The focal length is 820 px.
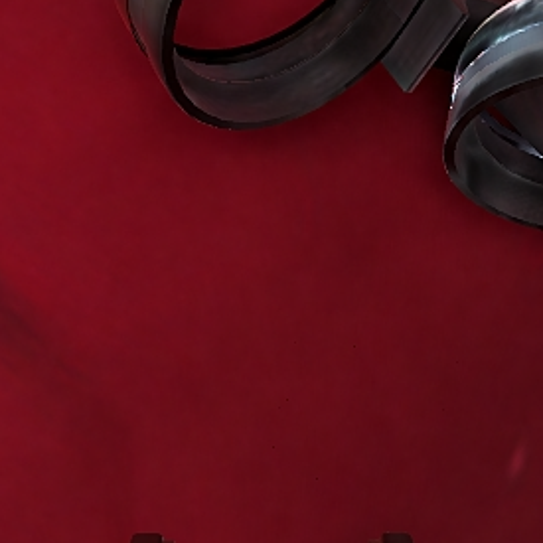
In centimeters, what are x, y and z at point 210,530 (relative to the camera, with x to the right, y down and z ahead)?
(-1.5, 6.1, 18.7)

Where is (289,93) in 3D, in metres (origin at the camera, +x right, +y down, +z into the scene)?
(0.004, -0.045, 0.215)

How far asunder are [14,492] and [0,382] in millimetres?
26

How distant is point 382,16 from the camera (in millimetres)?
211

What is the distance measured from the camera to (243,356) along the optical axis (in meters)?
0.20

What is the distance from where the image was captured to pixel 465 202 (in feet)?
0.74

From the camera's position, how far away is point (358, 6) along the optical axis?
0.21 metres

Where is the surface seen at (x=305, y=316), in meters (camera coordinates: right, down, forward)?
(0.008, 0.012, 0.207)

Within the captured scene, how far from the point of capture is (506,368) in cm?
21.4

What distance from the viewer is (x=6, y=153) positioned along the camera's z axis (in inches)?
8.04

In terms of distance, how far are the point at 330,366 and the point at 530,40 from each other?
86 mm

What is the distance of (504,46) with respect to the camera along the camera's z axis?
0.18 metres

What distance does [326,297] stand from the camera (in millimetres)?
210

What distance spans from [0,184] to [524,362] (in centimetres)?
14.1

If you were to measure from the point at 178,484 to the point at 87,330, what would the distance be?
43 mm

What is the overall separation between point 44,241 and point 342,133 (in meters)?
0.08

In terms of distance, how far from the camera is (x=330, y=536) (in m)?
0.19
